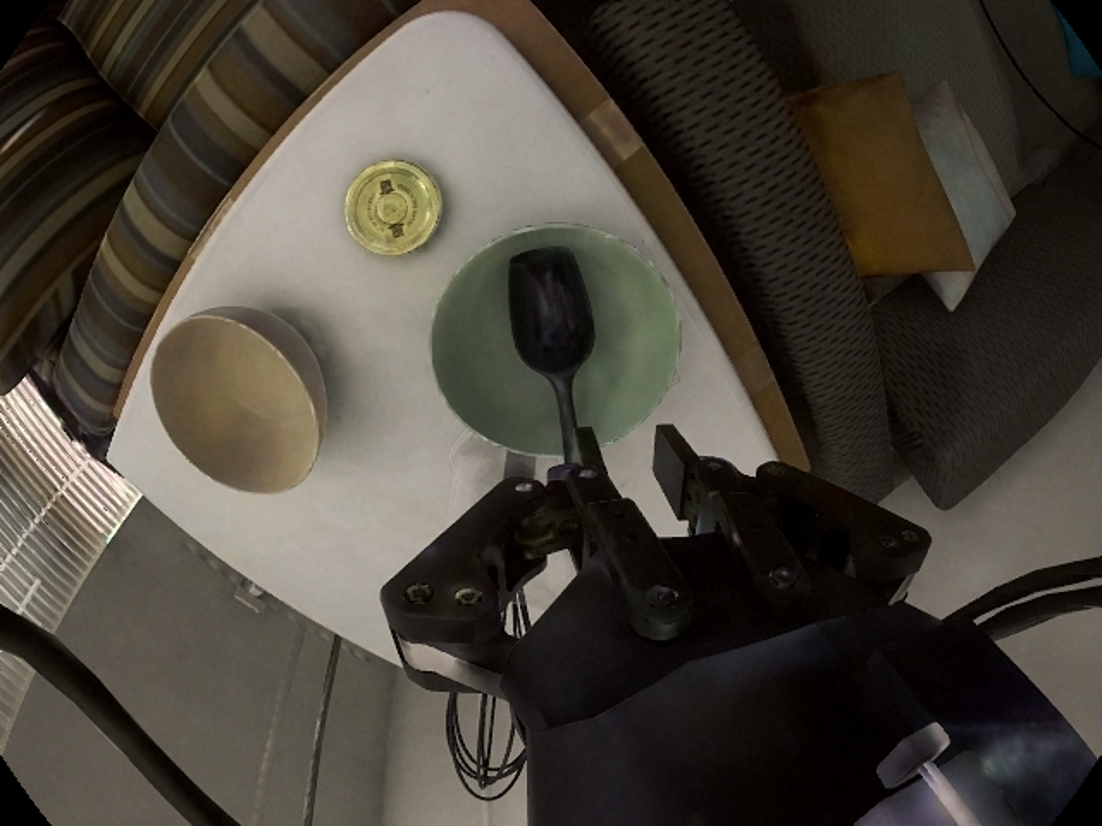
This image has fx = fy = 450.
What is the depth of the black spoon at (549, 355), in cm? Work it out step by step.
Actual span ≈ 4.6 cm
Opposite edges: (522, 361), (592, 348)
Apparent span = sqrt((592 - 522)^2 + (361 - 348)^2) = 71 px
Depth = focal length * actual span / apparent span = 450 * 4.6 / 71 = 29.2 cm
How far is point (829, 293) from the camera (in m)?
0.374
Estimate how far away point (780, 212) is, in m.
0.332
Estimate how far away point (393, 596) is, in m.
0.079
